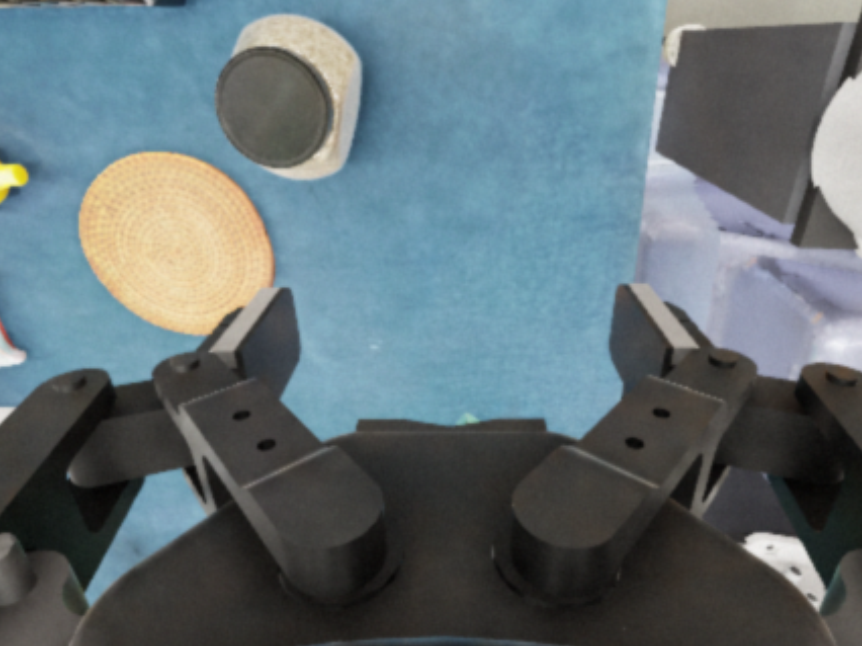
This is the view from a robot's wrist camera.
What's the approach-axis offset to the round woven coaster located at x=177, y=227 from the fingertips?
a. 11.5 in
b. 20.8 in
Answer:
a
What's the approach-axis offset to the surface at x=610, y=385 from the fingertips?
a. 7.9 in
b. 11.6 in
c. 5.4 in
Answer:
b
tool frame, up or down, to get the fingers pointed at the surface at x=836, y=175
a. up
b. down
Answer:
b
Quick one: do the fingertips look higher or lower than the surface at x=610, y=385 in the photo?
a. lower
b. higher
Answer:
b
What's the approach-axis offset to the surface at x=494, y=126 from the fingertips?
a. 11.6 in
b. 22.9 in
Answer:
a
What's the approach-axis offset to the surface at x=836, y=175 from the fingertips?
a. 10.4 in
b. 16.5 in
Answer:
a
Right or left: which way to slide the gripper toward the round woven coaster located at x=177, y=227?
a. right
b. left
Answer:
b
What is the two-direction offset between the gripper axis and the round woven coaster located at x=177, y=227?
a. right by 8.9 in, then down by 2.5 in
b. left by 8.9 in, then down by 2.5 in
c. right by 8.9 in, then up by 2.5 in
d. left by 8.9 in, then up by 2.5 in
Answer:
b
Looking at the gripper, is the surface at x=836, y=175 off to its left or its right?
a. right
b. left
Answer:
a
